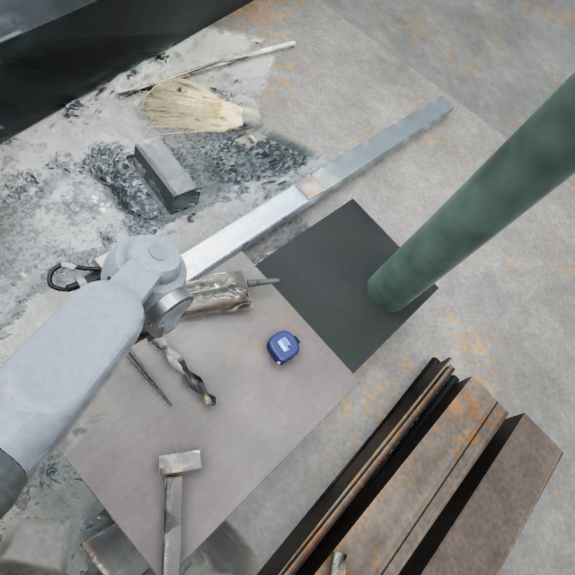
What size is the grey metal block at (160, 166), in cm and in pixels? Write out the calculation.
Real size ≈ 21.9 cm
Edges: (142, 141), (191, 207)
Size in pixels = √((191 − 142)² + (207 − 141)²) = 82 px
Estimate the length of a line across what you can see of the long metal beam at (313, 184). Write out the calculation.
Real size ≈ 8.1 cm
Edges: (308, 175), (321, 197)
Size in pixels = √((321 − 308)² + (197 − 175)²) = 26 px
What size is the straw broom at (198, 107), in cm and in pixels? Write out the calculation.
Real size ≈ 36.4 cm
Edges: (145, 98), (260, 118)
Size in pixels = √((260 − 145)² + (118 − 98)²) = 117 px
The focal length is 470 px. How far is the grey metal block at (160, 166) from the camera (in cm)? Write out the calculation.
Depth = focal length × real size / size in pixels = 470 × 21.9 / 82 = 125.5 cm
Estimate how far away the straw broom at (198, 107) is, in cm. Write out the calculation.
Depth = focal length × real size / size in pixels = 470 × 36.4 / 117 = 146.2 cm
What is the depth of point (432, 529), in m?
1.131
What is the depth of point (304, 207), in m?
1.456
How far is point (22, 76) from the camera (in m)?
1.179
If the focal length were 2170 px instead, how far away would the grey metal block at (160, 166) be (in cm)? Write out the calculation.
Depth = focal length × real size / size in pixels = 2170 × 21.9 / 82 = 579.5 cm
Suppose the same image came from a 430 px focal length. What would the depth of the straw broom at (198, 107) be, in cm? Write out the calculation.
Depth = focal length × real size / size in pixels = 430 × 36.4 / 117 = 133.8 cm
